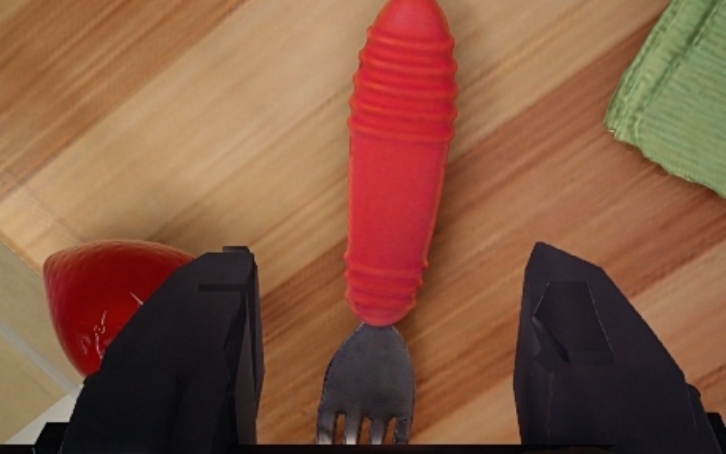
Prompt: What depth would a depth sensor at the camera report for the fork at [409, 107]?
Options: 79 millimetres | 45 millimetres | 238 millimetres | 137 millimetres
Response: 238 millimetres

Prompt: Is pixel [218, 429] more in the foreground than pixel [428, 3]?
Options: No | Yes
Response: Yes

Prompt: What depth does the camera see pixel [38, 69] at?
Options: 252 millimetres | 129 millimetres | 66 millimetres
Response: 252 millimetres

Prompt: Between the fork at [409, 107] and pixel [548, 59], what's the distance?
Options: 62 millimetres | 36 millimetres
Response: 36 millimetres

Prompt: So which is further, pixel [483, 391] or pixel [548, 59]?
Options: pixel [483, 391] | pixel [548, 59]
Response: pixel [483, 391]

